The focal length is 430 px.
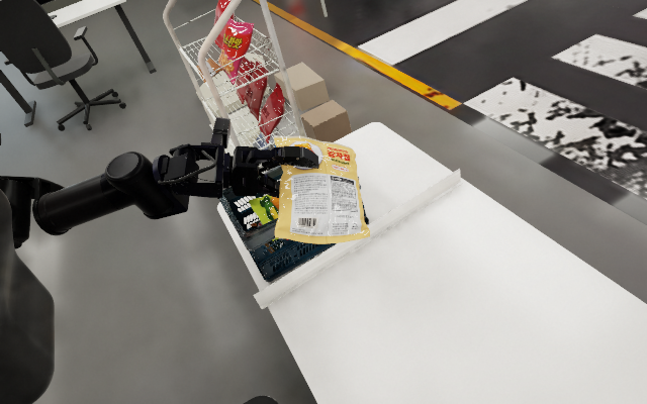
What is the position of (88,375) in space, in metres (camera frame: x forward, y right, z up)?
(1.878, -1.039, -0.766)

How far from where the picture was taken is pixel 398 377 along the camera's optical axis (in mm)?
786

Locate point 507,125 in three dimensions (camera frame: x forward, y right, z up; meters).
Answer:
(2.425, 1.053, 0.435)

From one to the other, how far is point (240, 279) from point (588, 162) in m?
1.796

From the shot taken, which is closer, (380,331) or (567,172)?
(380,331)

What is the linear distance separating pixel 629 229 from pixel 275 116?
151.7cm

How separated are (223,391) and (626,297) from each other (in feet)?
4.638

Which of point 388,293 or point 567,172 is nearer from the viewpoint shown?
point 388,293

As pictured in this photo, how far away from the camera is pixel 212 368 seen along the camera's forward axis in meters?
1.754

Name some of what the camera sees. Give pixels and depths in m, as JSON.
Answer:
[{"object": "white divider strip", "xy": [267, 297], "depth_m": 0.974}, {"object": "wire rack", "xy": [214, 34], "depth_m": 1.333}, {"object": "yellow snack bag", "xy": [333, 203], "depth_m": 0.785}, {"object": "red snack bag", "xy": [255, 94], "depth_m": 1.784}]

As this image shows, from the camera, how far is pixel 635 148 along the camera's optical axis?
206.4 cm

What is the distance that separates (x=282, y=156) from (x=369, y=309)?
0.382m

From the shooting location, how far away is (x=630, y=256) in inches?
65.63

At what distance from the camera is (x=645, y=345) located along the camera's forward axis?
723 mm

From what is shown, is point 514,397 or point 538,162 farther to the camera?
point 538,162

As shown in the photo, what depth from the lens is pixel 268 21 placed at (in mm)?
1389

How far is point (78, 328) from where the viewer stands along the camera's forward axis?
2.093m

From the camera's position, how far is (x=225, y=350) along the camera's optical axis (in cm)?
179.8
